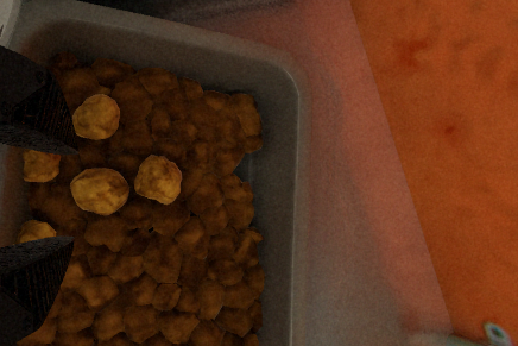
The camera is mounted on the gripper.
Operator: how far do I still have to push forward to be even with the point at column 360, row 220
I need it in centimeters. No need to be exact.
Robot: 17 cm
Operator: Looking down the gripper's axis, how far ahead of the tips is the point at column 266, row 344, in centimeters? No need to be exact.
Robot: 10 cm
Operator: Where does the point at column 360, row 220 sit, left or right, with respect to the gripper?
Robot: Right
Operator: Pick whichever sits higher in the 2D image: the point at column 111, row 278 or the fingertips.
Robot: The fingertips
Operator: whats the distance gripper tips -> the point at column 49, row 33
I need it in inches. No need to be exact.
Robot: 4 in
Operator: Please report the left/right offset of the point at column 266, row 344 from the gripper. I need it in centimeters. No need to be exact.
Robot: 10 cm right
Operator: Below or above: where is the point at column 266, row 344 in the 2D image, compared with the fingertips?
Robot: Below
